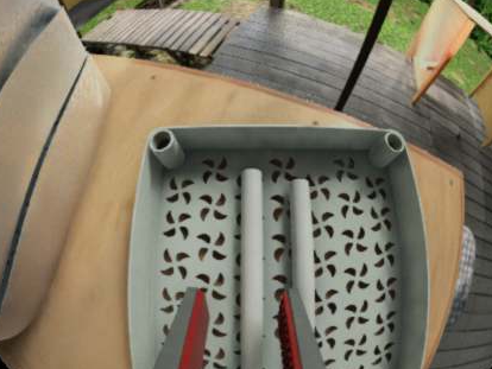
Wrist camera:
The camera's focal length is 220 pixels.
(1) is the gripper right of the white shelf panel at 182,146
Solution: Yep
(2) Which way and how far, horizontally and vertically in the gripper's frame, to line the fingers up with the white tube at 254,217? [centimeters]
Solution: Right by 0.6 cm / up by 2.6 cm
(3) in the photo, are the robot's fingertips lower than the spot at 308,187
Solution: Yep
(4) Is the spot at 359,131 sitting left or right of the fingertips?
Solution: Right
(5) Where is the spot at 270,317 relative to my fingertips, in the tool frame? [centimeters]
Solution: Right by 1.5 cm / down by 2.7 cm / forward by 1.3 cm
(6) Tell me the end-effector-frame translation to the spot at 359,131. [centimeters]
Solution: Right by 7.3 cm / up by 7.1 cm / forward by 6.5 cm
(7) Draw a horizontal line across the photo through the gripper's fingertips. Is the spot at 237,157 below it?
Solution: Nope
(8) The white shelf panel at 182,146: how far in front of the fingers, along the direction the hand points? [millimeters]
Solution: 80 mm
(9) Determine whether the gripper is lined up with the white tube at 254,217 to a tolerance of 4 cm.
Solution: Yep
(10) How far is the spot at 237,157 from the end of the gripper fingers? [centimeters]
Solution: 9.3 cm
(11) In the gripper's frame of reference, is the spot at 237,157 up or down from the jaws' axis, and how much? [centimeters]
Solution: Up by 5.0 cm
